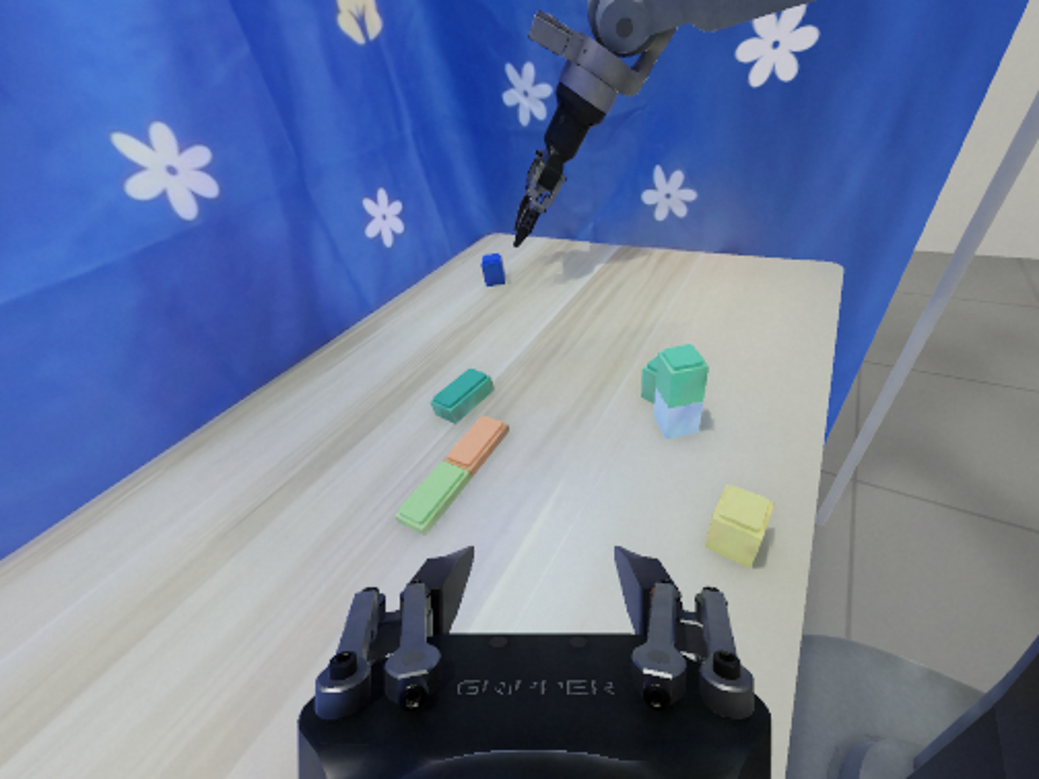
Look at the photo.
How wide does the green brick near (675, 371) measure, in cm? Leave out the unit.
4.2
Find the distance between the green brick near (675, 371) and the yellow square brick near (734, 540). In cm, please. Leave out the unit.
13.2
Give the true size of the yellow square brick near (734, 540) along its longest axis. In cm, please. Leave out the unit.
5.0
Which is closer to the camera if you compare the yellow square brick near (734, 540) and the light green flat brick near (442, 495)?
yellow square brick
Tell me which of the light blue brick near (673, 419) and the dark green flat brick near (477, 382) is more distant from the lens.
dark green flat brick
